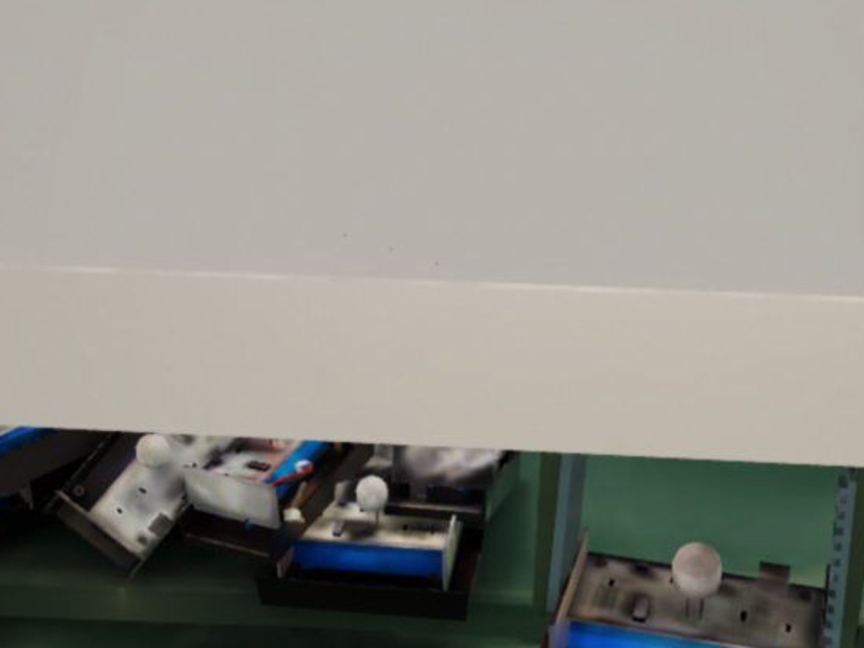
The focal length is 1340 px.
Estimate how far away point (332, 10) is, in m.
0.200
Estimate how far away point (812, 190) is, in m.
0.205
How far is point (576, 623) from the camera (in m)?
0.366
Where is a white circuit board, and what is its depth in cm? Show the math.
Position in the image: (609, 579)
Edges: (556, 604), (825, 647)
Span in the image = sqrt((825 - 556)^2 + (647 - 604)^2) = 272 px
Physical span: about 7.1 cm
Depth = focal length * physical span / span in the image = 1340 * 7.1 / 272 = 35.0 cm
